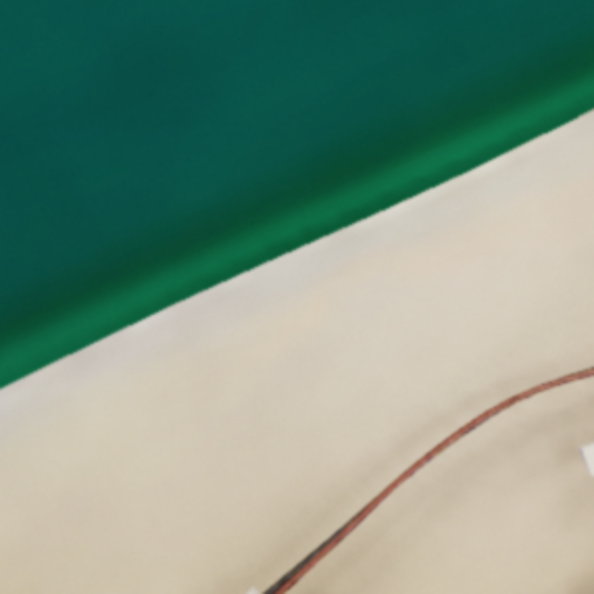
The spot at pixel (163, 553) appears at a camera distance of 12 centimetres.
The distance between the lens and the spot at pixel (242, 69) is 13 centimetres.
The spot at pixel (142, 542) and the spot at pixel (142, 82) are 6 centimetres apart.
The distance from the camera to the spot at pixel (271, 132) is 13 centimetres.
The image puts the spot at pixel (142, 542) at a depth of 12 centimetres.
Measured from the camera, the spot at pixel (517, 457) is 12 centimetres away.
